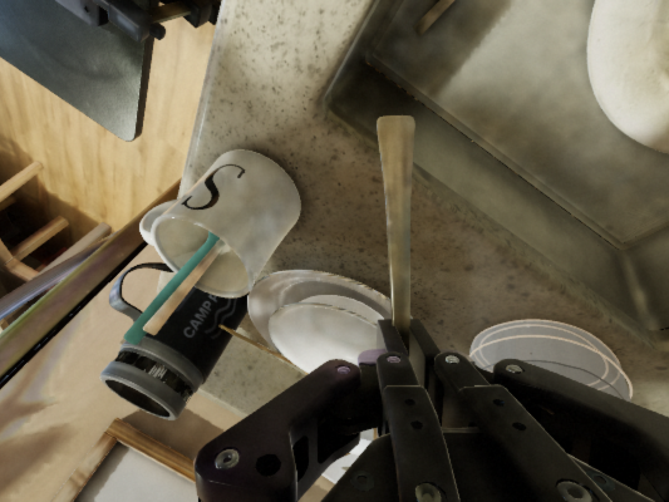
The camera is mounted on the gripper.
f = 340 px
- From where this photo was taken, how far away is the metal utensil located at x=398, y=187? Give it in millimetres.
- I'd say 157 millimeters.
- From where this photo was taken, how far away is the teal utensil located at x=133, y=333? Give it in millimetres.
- I'd say 287 millimeters.
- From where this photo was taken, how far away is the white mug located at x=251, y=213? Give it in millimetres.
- I'd say 272 millimeters.
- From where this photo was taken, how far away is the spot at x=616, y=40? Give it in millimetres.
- I'd say 294 millimeters.
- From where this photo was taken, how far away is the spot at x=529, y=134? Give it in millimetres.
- I'd say 384 millimeters.
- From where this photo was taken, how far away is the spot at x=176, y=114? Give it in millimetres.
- I'd say 1358 millimeters.
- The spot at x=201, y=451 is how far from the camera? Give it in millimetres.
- Maybe 78 millimeters.
